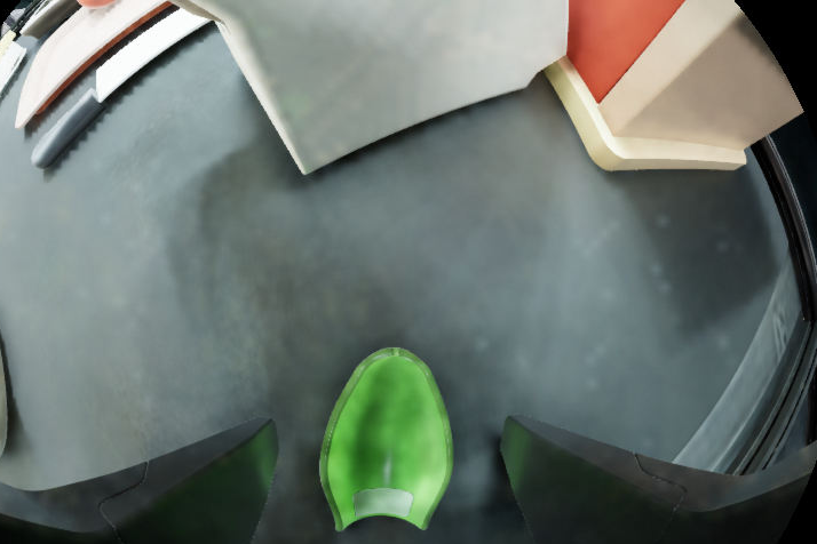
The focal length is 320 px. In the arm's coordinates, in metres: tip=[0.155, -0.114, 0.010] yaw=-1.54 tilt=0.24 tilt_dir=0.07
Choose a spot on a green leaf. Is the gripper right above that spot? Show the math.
Green leaf: pixel (407, 428)
Going straight down, the gripper lands at: (390, 429)
Offset right in the image ≈ 0.005 m
Offset up in the image ≈ 0.001 m
Image right, in the arm's axes = (cos(yaw), sin(yaw)) = (cos(-1.54), sin(-1.54)) = (0.031, -1.000)
Image up, in the arm's axes = (-sin(yaw), cos(yaw)) = (1.000, 0.031)
Move = offset right × image right + offset up × image up = 0.005 × (0.031, -1.000) + 0.001 × (1.000, 0.031) = (0.001, -0.005) m
Goal = tip + move = (0.155, -0.114) + (0.001, -0.005) = (0.156, -0.119) m
Length of the move = √(0.001² + (-0.005)²) = 0.005 m
Lined up (within 0.02 m)? 0.005 < 0.02, so yes
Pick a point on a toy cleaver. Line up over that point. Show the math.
Toy cleaver: pixel (161, 31)
Going straight down, the gripper lands at: (390, 429)
Offset right in the image ≈ -0.119 m
Offset up in the image ≈ 0.181 m
Image right, in the arm's axes = (cos(yaw), sin(yaw)) = (cos(-1.54), sin(-1.54)) = (0.031, -1.000)
Image up, in the arm's axes = (-sin(yaw), cos(yaw)) = (1.000, 0.031)
Move = offset right × image right + offset up × image up = -0.119 × (0.031, -1.000) + 0.181 × (1.000, 0.031) = (0.177, 0.125) m
Goal = tip + move = (0.155, -0.114) + (0.177, 0.125) = (0.332, 0.011) m
Length of the move = √(0.177² + 0.125²) = 0.217 m
Lined up before the move (within 0.02 m)? 0.217 ≥ 0.02, so no
